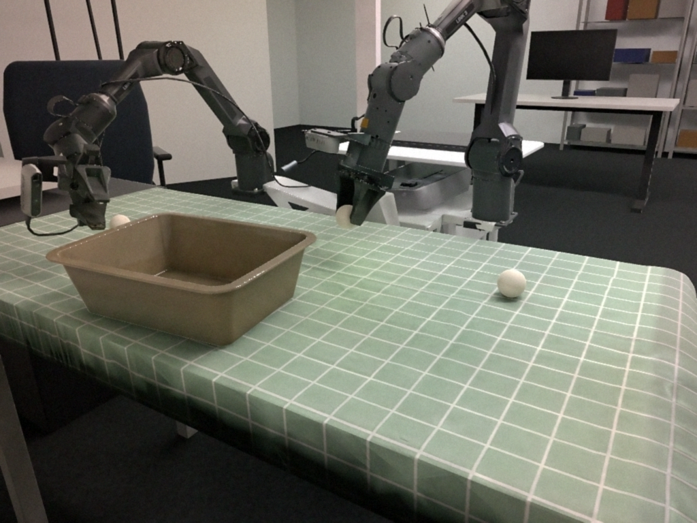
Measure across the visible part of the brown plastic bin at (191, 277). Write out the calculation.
Physical span ~ 32.4 cm
Endpoints: (45, 255), (293, 293)
Apparent span = sqrt((293 - 45)**2 + (293 - 255)**2) = 251 px
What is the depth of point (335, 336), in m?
0.668
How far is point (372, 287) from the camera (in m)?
0.802
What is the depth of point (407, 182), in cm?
132.7
